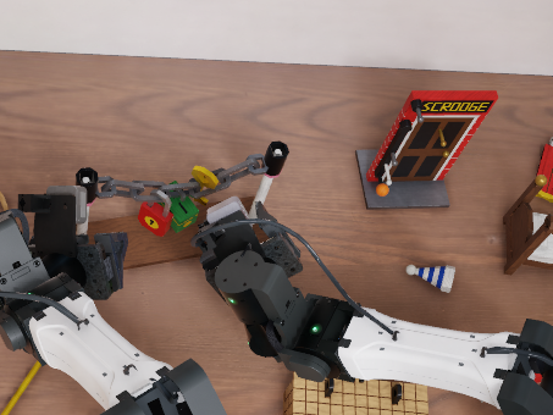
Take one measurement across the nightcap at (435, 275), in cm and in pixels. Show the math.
Actual size ≈ 6.8 cm
Opposite edges: (406, 268), (452, 280)
Apparent size = √((452 - 406)² + (280 - 268)²) = 48 px
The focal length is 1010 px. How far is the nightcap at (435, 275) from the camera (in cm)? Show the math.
Depth = focal length × actual size / apparent size = 1010 × 6.8 / 48 = 143.1 cm
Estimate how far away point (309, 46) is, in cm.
158.2
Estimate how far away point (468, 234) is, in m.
1.510
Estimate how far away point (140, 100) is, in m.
1.530
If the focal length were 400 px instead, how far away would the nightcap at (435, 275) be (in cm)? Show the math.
Depth = focal length × actual size / apparent size = 400 × 6.8 / 48 = 56.7 cm
